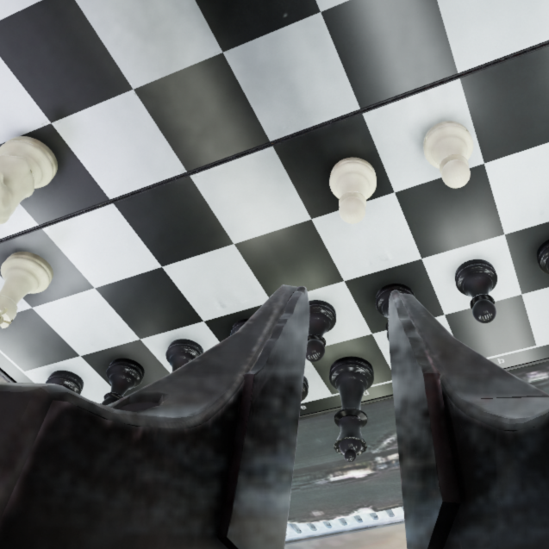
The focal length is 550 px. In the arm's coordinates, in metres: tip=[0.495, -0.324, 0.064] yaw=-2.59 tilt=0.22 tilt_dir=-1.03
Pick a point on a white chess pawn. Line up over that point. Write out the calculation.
White chess pawn: at (359, 178)
Going straight down, the gripper lands at: (350, 214)
Error right in the picture ≈ 0.003 m
Error up in the picture ≈ 0.003 m
Picture right, in the arm's axes = (cos(yaw), sin(yaw)) = (cos(-2.59), sin(-2.59)) = (-0.852, -0.524)
Picture up, in the arm's axes = (-sin(yaw), cos(yaw)) = (0.524, -0.852)
Move = error right × picture right + error up × picture up = 0.003 × (-0.852, -0.524) + 0.003 × (0.524, -0.852) = (-0.001, -0.004) m
New position = tip + move = (0.495, -0.324) + (-0.001, -0.004) = (0.494, -0.328) m
Distance to move = √((-0.001)² + (-0.004)²) = 0.004 m
Lined up already (within 0.02 m)? 0.004 < 0.02, so yes
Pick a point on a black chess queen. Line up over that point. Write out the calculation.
Black chess queen: at (352, 372)
Going straight down, the gripper lands at: (350, 214)
Error right in the picture ≈ 0.000 m
Error up in the picture ≈ -0.095 m
Picture right, in the arm's axes = (cos(yaw), sin(yaw)) = (cos(-2.59), sin(-2.59)) = (-0.852, -0.524)
Picture up, in the arm's axes = (-sin(yaw), cos(yaw)) = (0.524, -0.852)
Move = error right × picture right + error up × picture up = 0.000 × (-0.852, -0.524) + (-0.095) × (0.524, -0.852) = (-0.050, 0.081) m
New position = tip + move = (0.495, -0.324) + (-0.050, 0.081) = (0.445, -0.243) m
Distance to move = √((-0.050)² + 0.081²) = 0.095 m
Lined up already (within 0.02 m)? 0.095 ≥ 0.02, so no
